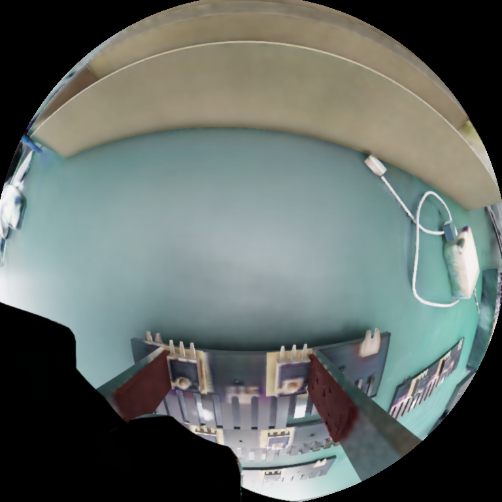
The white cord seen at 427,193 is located 20 cm from the end effector's fingertips.
